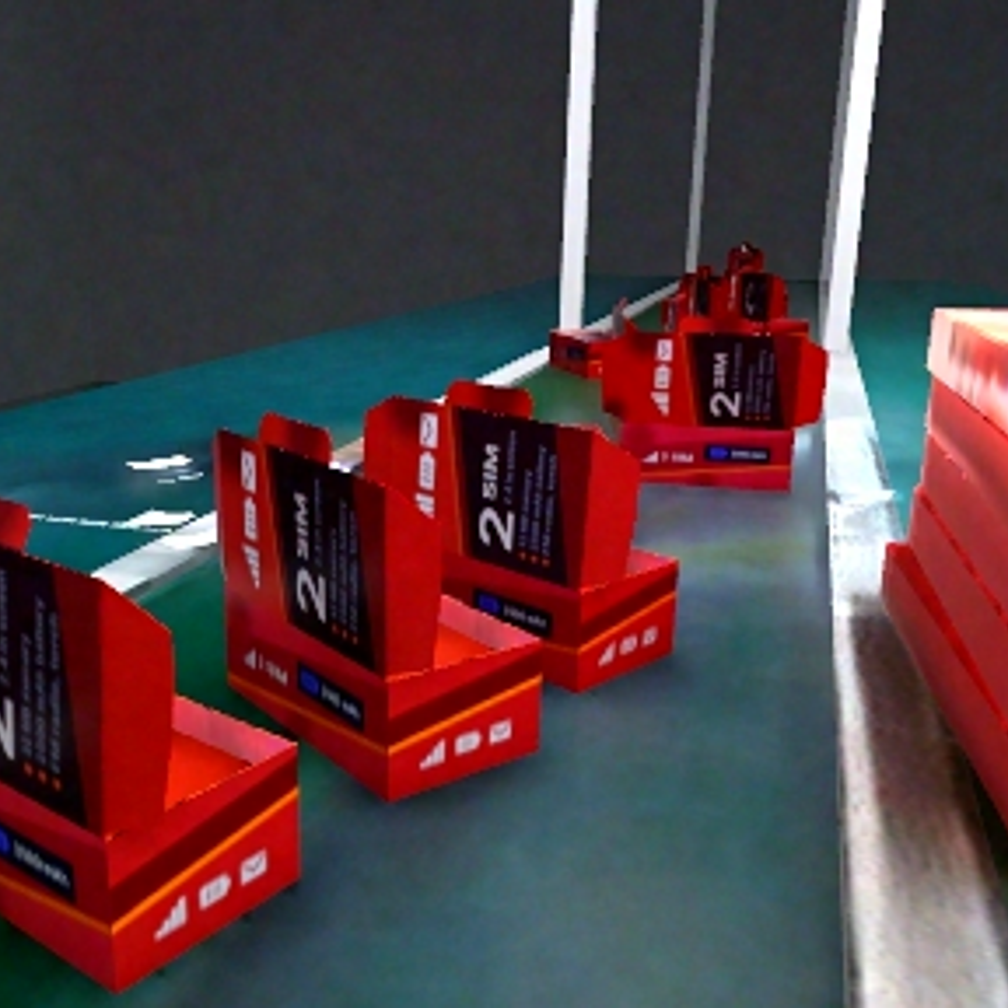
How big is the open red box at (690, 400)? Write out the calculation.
Real size: about 18.0 cm
Endpoints: (602, 395), (821, 409)
Size in the image = sqrt((821 - 602)^2 + (409 - 395)^2) = 219 px
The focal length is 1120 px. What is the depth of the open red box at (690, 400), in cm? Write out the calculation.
Distance = focal length * real size / size in the image = 1120 * 18.0 / 219 = 92.1 cm
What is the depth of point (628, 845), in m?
0.422
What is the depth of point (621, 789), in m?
0.463
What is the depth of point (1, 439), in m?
1.128
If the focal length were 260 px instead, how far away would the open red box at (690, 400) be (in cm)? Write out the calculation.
Distance = focal length * real size / size in the image = 260 * 18.0 / 219 = 21.4 cm
